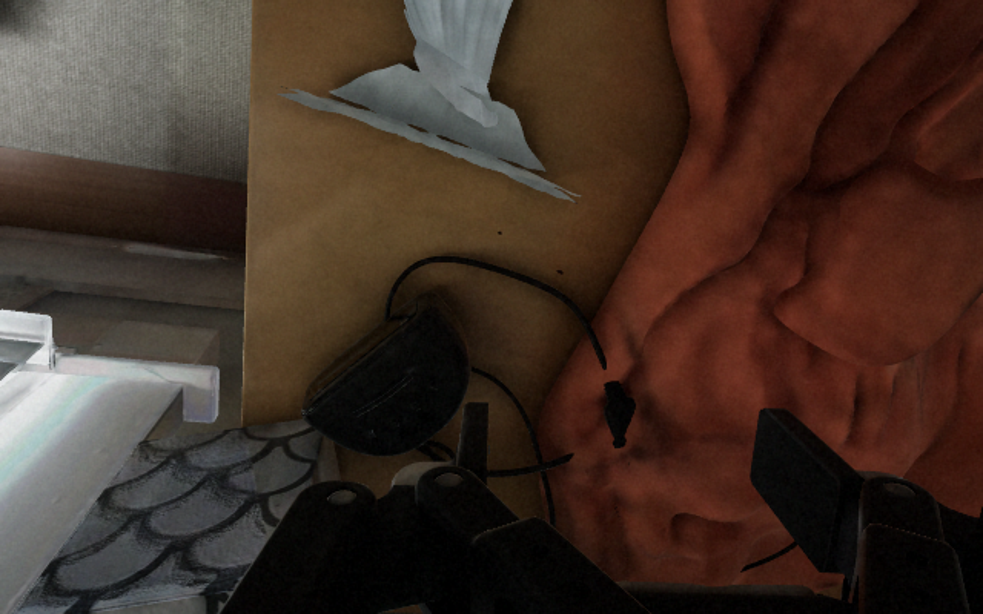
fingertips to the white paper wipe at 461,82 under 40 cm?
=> Yes
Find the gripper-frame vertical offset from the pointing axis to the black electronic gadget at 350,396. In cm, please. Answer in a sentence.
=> The TCP, moving up or down in the end effector's frame to center on the black electronic gadget at 350,396, needs to go 5.6 cm down.
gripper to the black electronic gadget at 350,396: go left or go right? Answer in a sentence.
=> I'm going with left.
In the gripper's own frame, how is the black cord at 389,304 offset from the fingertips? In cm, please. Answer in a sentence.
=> In the end effector's frame, the offset from the fingertips to the black cord at 389,304 is 9.4 cm to the left, 1.4 cm down and 19.0 cm forward.
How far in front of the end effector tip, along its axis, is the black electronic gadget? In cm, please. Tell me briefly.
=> 15.2 cm or so.
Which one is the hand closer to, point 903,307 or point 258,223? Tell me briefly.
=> point 903,307
